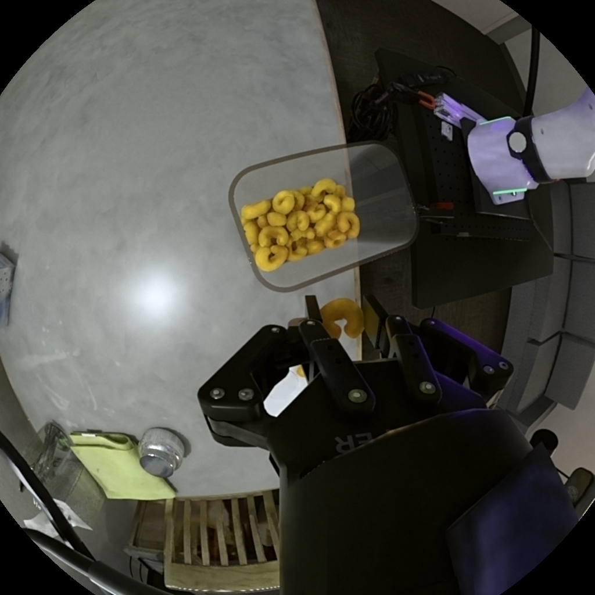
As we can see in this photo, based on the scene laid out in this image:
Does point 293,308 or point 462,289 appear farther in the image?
point 462,289

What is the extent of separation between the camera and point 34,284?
0.248 m

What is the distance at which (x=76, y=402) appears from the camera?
0.979 ft

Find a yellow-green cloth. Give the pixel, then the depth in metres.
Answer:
[96, 454], 0.299 metres

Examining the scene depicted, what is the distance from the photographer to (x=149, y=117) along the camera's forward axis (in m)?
0.250

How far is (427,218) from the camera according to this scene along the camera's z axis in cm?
36.0

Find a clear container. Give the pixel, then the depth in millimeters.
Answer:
(389, 200), 231 millimeters

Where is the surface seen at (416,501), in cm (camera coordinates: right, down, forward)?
(1.9, 3.2, 2.7)

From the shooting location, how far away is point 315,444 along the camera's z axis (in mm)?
63

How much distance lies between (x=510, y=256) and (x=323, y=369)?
27.44 inches

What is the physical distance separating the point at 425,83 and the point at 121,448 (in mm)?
918

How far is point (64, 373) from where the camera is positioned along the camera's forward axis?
0.937ft

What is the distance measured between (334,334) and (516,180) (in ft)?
1.446

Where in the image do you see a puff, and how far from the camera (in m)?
(355, 228), 0.300 m

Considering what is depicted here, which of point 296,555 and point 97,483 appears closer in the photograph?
point 296,555

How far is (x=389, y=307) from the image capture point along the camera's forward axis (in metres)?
1.261

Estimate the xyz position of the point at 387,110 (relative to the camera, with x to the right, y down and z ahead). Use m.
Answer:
(0.180, -0.374, 0.375)

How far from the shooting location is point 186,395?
343mm

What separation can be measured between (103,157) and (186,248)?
0.683ft

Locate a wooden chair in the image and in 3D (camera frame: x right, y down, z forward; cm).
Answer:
[266,576], at (-9.4, 84.4, 39.8)

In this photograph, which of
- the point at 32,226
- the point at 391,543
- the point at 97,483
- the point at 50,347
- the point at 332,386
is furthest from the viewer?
the point at 97,483
